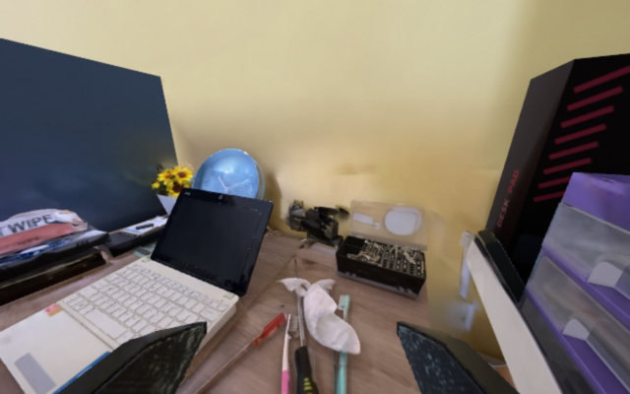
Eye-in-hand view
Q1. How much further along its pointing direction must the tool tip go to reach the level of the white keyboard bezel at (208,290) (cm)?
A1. 23.6 cm

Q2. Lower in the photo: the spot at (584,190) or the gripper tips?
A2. The gripper tips

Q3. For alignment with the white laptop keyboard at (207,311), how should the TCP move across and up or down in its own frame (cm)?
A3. 15.1 cm to the left and 11.1 cm down

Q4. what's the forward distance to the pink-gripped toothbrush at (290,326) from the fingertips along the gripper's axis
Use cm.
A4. 19.0 cm

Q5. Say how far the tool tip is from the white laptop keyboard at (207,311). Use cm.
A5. 27.2 cm

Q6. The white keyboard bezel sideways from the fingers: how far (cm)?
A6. 17.0 cm to the left

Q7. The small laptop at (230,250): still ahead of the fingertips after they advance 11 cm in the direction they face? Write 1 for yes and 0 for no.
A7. 1

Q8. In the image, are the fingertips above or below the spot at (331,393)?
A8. Above

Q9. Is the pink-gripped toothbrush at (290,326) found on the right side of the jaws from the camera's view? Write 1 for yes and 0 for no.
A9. 0

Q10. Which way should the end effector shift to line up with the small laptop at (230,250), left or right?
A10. Left

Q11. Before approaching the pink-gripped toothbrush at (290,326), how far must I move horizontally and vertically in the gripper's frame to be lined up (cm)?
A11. 2.8 cm to the left and 12.7 cm down

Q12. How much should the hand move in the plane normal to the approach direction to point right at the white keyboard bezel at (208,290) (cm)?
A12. 17.0 cm to the left and 9.7 cm down

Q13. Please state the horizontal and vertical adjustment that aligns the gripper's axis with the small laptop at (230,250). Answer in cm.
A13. 14.8 cm to the left and 4.2 cm down

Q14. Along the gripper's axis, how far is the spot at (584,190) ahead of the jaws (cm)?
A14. 7.9 cm

